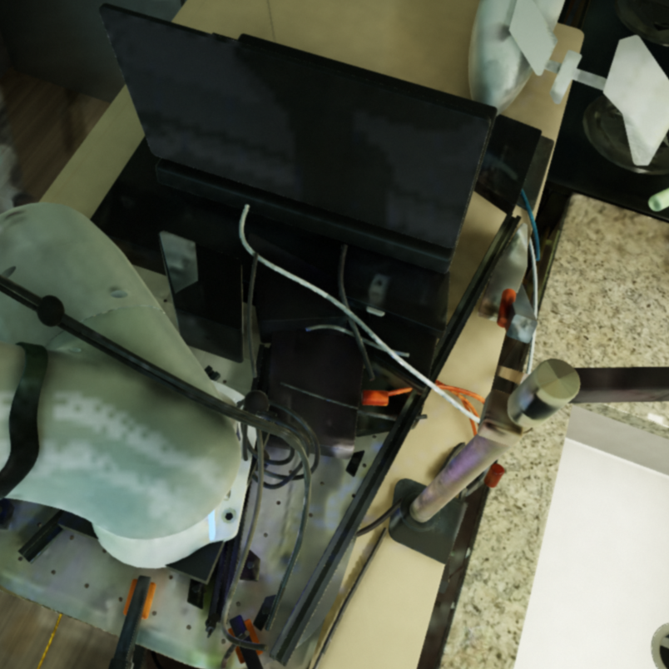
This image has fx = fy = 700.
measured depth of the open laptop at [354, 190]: 81.6 cm
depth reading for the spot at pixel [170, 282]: 84.8 cm
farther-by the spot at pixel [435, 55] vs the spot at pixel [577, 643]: 23.9 cm
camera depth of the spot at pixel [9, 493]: 38.5 cm
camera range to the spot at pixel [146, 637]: 72.8 cm
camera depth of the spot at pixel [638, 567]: 107.0 cm
